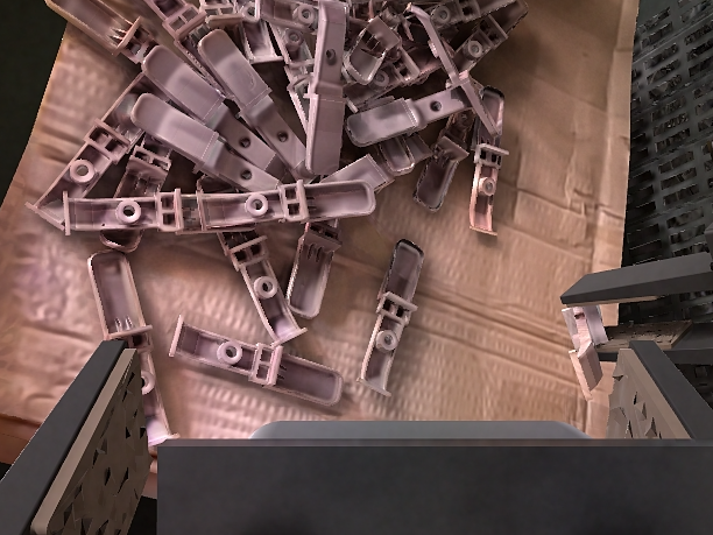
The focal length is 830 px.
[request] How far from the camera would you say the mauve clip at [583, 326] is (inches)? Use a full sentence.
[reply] Measured from the camera, the mauve clip at [583, 326] is 14.3 inches away.
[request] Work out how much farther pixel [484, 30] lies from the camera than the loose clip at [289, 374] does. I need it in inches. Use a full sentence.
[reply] The offset in depth of pixel [484, 30] relative to the loose clip at [289, 374] is 4.7 inches.
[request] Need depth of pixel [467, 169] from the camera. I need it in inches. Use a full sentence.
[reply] Pixel [467, 169] is at a depth of 21.9 inches.
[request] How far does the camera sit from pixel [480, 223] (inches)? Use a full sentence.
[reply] Relative to the camera, pixel [480, 223] sits at a depth of 21.5 inches.
